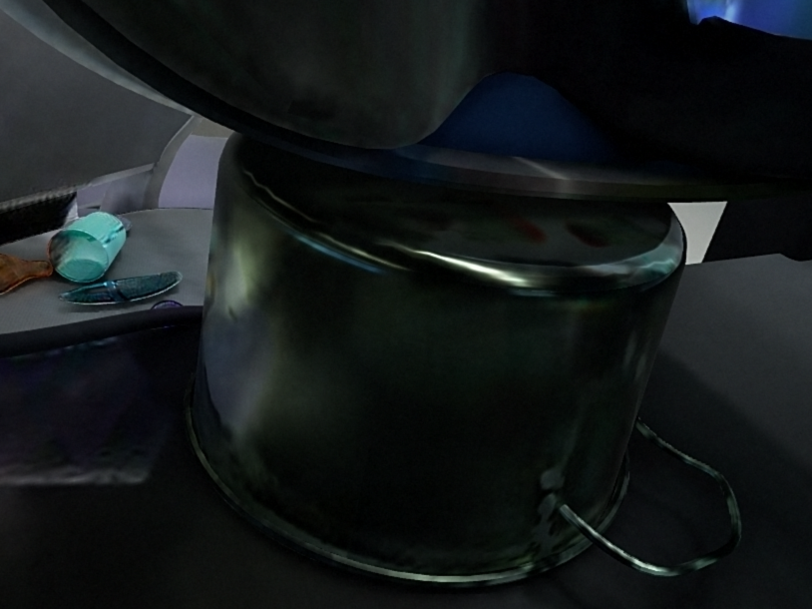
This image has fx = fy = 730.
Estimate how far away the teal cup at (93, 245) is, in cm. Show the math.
Real size ≈ 7.3 cm
Edges: (54, 268), (124, 229)
Size in the image = √((124 - 54)² + (268 - 229)²) = 80 px
Distance from the camera = focal length × real size / size in the image = 730 × 7.3 / 80 = 66.6 cm
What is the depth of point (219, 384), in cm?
12.2
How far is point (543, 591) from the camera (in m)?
0.128
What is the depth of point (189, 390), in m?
0.146
